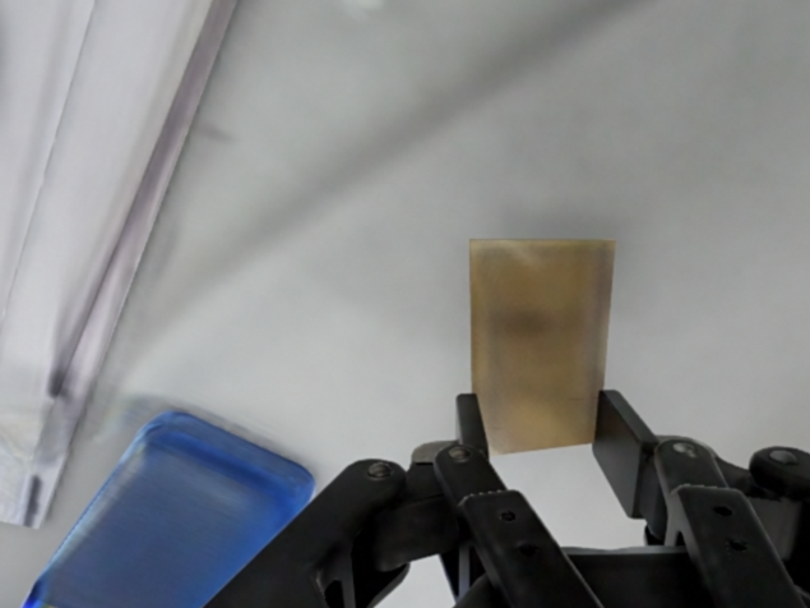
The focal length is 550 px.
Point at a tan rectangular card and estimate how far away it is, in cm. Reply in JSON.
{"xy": [546, 367], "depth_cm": 16.0}
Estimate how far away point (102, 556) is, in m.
0.168
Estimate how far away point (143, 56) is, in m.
0.170
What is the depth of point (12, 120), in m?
0.176
